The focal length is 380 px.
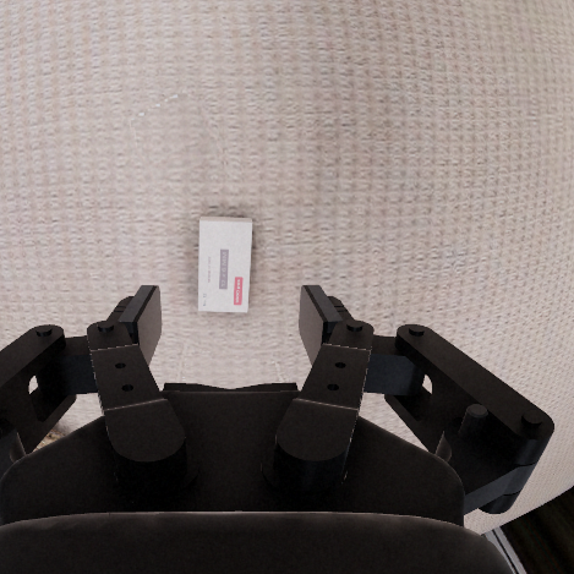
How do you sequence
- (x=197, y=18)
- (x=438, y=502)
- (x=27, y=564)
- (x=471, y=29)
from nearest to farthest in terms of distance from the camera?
(x=27, y=564) → (x=438, y=502) → (x=197, y=18) → (x=471, y=29)

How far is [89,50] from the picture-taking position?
172 millimetres

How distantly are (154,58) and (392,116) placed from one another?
0.15 m

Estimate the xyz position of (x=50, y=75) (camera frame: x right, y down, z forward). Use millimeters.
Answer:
(-142, -125, 173)

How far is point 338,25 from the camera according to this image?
19.1 cm

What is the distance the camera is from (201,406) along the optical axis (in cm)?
7.7

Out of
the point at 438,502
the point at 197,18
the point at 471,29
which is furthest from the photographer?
the point at 471,29

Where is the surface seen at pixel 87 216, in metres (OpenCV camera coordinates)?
(-0.123, -0.041, 0.209)

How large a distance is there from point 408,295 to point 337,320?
0.515 ft

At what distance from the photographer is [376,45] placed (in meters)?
0.20

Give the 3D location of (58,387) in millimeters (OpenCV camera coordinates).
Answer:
(-65, 33, 96)

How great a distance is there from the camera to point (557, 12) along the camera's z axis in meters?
0.20

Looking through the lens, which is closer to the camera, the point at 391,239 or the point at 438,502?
the point at 438,502

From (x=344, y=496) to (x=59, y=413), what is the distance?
0.274ft

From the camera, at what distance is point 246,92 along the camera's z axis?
0.20 metres

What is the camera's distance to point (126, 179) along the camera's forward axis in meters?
0.20

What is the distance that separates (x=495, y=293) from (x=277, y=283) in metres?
0.18

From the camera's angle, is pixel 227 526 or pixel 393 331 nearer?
pixel 227 526

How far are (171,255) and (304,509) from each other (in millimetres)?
195

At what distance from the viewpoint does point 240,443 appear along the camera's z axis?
0.223 ft

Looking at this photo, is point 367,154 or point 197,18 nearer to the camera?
point 197,18

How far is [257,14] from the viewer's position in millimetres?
181

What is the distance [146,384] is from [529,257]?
0.30 meters
